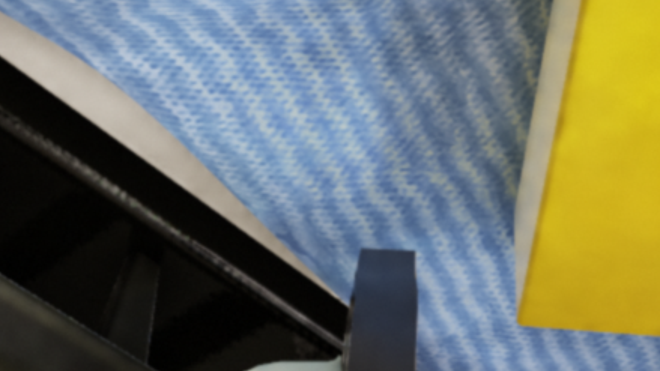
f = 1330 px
[request] Quick one: depth of point [54, 63]? In mm, please.
[reply] The depth of point [54, 63] is 241mm.
[request] depth from camera for the yellow block at [641, 15]
In mm, please.
[reply] The scene depth at the yellow block at [641, 15] is 181mm.
[request] How far into the scene is point [600, 208], counting from the camera? In mm, please.
[reply] Point [600, 208] is at a depth of 211mm.
[request] how far away is point [233, 265] from the yellow block at [641, 15]
In mm, please.
[reply] The actual distance between the yellow block at [641, 15] and point [233, 265] is close to 130mm.
[request] In the actual world, point [361, 310] is how far from point [510, 365]? In mm, please.
[reply] Measured in 3D, the distance from point [361, 310] to point [510, 365] is 143mm.
[request] For point [233, 265] and point [361, 310], whose distance to the camera is larger?
[reply] When point [233, 265] and point [361, 310] are compared by camera distance, the farther is point [233, 265].
